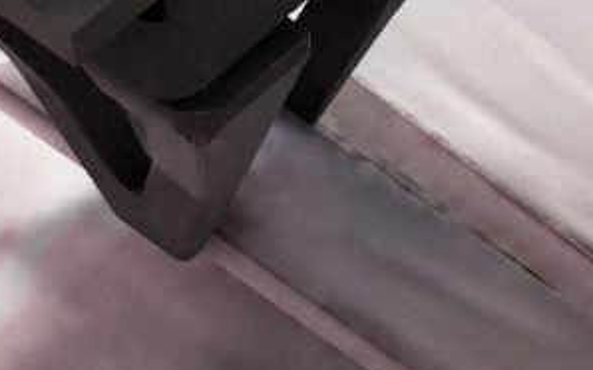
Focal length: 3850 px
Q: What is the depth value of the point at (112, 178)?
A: Its depth is about 0.532 m.
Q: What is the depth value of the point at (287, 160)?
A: Its depth is about 0.542 m.
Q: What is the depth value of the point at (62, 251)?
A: Its depth is about 0.572 m.
